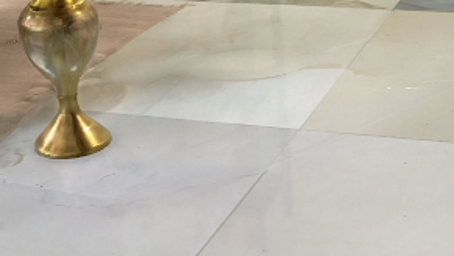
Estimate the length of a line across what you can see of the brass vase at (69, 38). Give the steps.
Physical size ~ 11.2 cm
Edge pixels: (21, 45), (99, 35)
Size in pixels = sqrt((99 - 21)**2 + (45 - 35)**2) = 79 px
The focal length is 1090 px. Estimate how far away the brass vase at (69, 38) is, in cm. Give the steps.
Distance from the camera = focal length * physical size / size in pixels = 1090 * 11.2 / 79 = 154.5 cm
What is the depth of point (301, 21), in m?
2.167
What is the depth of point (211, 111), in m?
1.746
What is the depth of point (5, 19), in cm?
229.9
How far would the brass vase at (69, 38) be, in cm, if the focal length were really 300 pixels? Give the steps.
Distance from the camera = focal length * physical size / size in pixels = 300 * 11.2 / 79 = 42.5 cm
